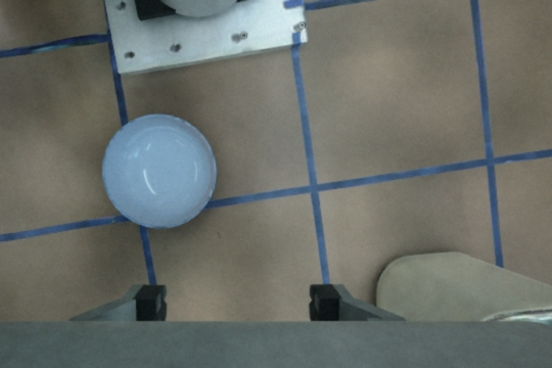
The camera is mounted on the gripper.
Q: How far does the blue bowl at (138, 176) sit from the gripper fingertips? Tell me briefly.
A: Around 30.0 centimeters to the blue bowl.
Q: In this wrist-cam shot, is the point at (407, 47) right of the fingers? (yes/no)
A: Yes
Q: Robot, how far up or down in your own frame do you need to shift to line up with the point at (407, 47)? Tell me briefly.
A: Estimate: 21.0 centimeters up.
Q: Quick one: gripper-relative move to the point at (222, 89), all three components? Answer in a sentence.
A: Move the gripper 2.3 centimeters left, 15.5 centimeters up and 27.9 centimeters forward.
